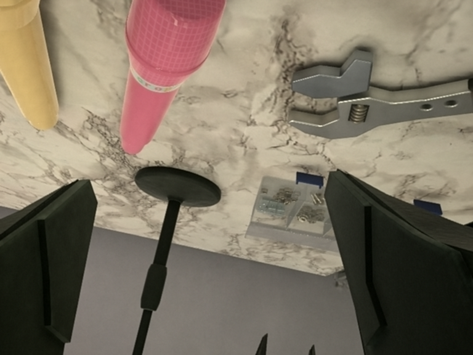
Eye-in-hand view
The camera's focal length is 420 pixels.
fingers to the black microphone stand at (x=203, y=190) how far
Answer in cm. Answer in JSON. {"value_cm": 35.9}
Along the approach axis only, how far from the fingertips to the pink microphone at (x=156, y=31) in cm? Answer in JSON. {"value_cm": 8.7}
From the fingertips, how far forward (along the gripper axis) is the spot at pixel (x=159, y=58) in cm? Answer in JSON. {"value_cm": 9.0}
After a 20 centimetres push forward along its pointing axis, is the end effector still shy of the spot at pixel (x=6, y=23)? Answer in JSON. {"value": false}
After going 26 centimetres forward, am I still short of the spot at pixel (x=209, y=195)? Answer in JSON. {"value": false}
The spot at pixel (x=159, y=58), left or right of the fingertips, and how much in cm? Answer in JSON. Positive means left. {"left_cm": 2.5}
